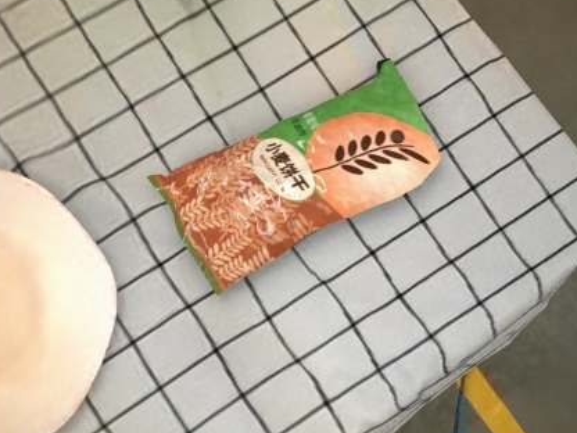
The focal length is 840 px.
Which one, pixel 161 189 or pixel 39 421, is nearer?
pixel 39 421

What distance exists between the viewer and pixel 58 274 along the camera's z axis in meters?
0.60

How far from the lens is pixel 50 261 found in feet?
1.96

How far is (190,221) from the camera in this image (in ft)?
1.98

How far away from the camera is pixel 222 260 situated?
0.60 m

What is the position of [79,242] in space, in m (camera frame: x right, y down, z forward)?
(-0.148, 0.018, 0.595)

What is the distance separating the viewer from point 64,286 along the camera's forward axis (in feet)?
1.96

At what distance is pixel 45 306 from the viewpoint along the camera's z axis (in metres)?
0.59

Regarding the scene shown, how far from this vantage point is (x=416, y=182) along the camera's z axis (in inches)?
24.27

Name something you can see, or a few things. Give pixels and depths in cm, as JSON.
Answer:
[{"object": "white plate", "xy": [24, 279], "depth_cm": 59.6}]

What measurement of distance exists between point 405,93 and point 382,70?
0.03 m

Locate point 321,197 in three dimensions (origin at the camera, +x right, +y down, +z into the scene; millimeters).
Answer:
(23, -13, 600)

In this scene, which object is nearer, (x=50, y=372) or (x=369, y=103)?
(x=50, y=372)

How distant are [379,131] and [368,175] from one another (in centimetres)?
3.5

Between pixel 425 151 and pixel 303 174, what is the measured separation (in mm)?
97

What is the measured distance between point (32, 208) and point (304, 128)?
7.96 inches

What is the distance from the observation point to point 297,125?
24.20 inches
